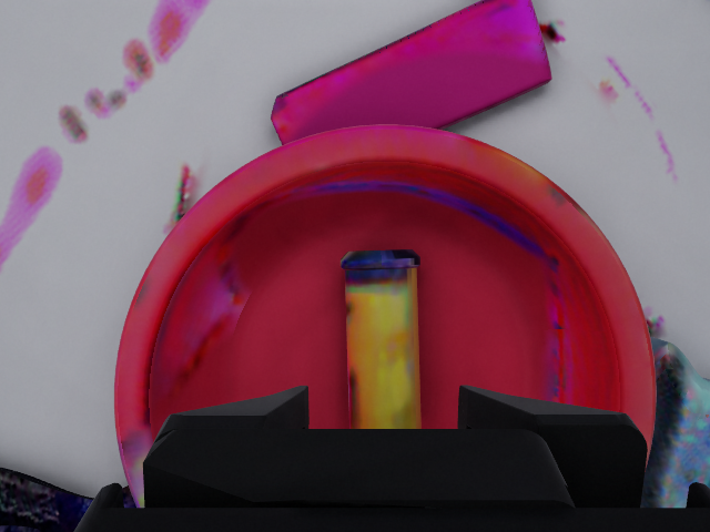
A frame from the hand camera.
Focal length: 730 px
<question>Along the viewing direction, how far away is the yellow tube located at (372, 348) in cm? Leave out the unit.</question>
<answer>26.8</answer>
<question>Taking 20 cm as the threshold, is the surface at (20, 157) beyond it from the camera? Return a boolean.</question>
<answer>true</answer>
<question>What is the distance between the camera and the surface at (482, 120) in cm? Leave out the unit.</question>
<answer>29.6</answer>
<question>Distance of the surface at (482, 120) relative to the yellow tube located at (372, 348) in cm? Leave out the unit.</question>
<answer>10.4</answer>
